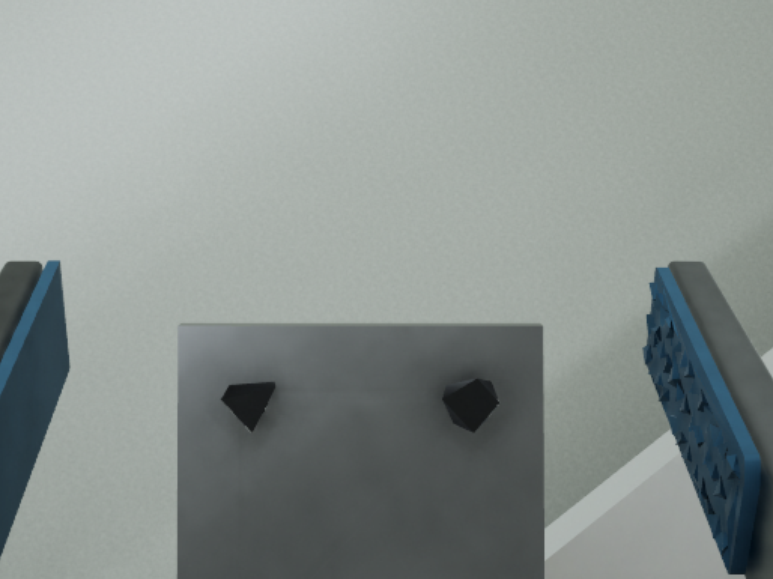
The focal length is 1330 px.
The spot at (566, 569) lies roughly 15.4 centimeters from the fingertips.
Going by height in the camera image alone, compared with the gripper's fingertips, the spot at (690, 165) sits higher.
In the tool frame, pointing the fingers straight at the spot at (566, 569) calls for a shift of 5.4 centimeters to the right and 11.9 centimeters down.
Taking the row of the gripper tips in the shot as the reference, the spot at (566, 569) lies below it.
